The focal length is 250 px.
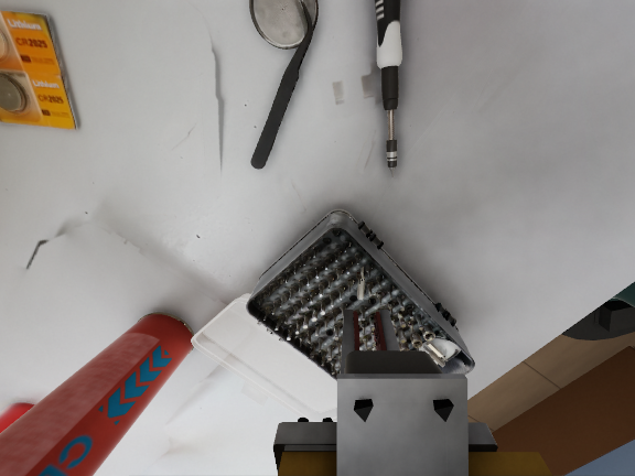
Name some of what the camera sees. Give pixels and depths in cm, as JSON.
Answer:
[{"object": "coin battery", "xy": [0, 89], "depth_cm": 18.9}]

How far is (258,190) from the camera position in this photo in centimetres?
19.8

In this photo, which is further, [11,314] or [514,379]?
[514,379]

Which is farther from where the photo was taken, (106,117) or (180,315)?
(180,315)

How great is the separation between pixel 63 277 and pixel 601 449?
1.865 metres

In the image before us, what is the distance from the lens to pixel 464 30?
0.143 m

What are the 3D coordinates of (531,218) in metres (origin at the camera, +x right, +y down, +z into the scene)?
(0.172, -0.015, 0.179)

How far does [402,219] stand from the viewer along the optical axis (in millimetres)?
192

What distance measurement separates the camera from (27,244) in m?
0.241

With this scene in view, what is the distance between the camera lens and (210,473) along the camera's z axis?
354 millimetres

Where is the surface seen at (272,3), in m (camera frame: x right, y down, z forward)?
(-0.023, -0.137, 0.152)

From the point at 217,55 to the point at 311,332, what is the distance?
0.195m

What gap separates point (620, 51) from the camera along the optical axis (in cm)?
13.4

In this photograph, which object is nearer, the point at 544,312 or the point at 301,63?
the point at 301,63

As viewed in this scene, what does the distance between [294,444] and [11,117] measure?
0.272m

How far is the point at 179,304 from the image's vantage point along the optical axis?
0.249 m

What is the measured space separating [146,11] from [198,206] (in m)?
0.120

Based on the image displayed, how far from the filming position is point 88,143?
0.201 m
